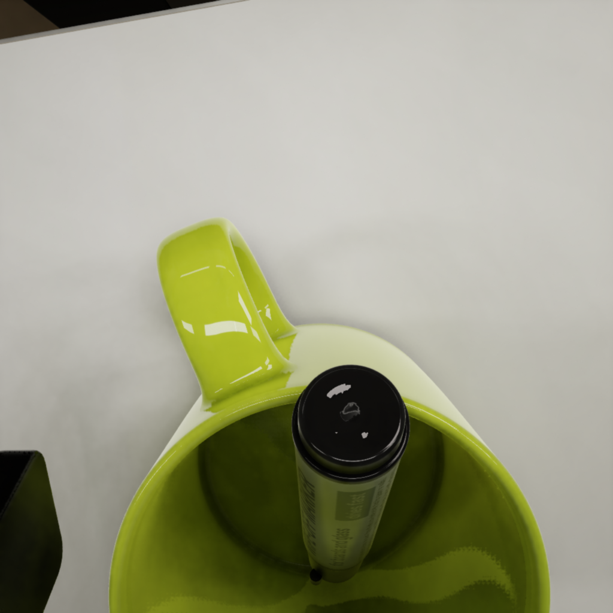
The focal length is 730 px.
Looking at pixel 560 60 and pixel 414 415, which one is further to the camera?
pixel 560 60

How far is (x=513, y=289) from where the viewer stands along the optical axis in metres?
0.23

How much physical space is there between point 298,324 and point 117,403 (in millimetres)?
63

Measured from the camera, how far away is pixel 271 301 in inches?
8.15

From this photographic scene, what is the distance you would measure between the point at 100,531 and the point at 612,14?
0.740 ft

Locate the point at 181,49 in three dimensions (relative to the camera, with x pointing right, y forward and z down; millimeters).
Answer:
(-37, 218, -77)

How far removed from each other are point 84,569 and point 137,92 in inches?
6.03

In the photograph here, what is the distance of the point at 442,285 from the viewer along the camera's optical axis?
0.23 metres

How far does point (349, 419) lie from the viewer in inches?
4.39

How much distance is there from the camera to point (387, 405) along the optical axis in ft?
0.37

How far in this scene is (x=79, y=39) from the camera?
21.8cm

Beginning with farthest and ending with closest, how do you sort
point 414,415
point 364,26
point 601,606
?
point 601,606
point 364,26
point 414,415

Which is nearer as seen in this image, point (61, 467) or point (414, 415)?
point (414, 415)

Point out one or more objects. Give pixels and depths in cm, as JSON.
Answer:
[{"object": "marker", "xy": [353, 463], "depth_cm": 10.8}]

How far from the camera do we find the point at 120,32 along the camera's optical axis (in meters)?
0.22

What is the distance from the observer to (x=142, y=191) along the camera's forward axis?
0.22 metres

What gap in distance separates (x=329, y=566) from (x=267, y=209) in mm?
105

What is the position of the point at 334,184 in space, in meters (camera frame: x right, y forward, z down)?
(0.009, 0.223, -0.037)
